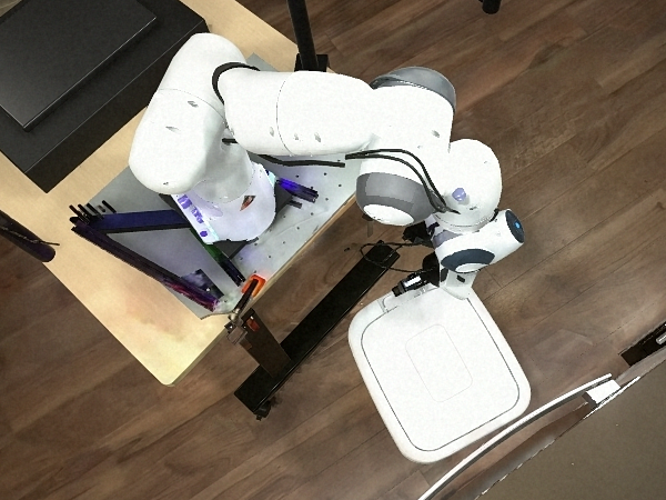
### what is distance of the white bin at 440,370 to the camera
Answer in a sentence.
It's about 1.39 m away.

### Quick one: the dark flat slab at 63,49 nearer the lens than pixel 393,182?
no

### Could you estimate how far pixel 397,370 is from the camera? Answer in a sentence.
The camera is 1.40 m from pixel 397,370.

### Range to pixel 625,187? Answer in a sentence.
It's about 2.14 m away.

